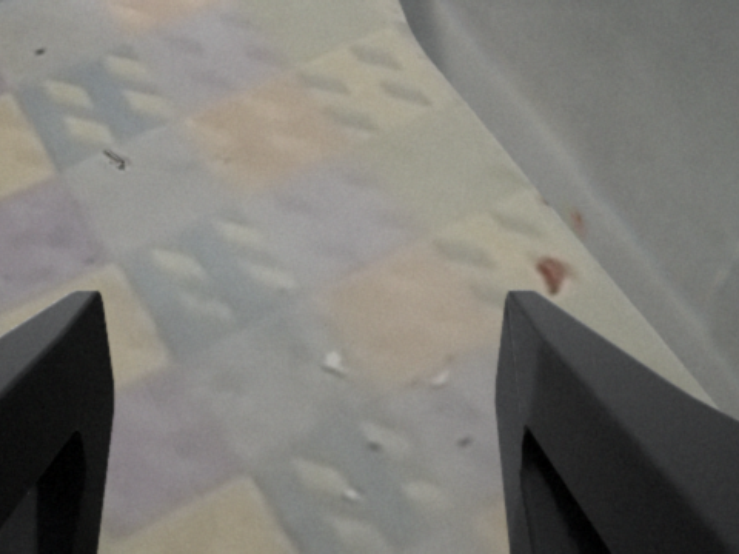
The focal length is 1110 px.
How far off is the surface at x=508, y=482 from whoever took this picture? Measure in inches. 4.2in
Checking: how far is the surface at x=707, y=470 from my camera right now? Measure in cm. 6.5cm
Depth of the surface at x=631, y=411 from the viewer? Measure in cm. 7.5cm
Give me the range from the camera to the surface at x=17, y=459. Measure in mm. 80mm
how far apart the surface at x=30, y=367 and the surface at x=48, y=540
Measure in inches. 0.8in
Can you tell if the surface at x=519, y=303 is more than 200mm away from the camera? no
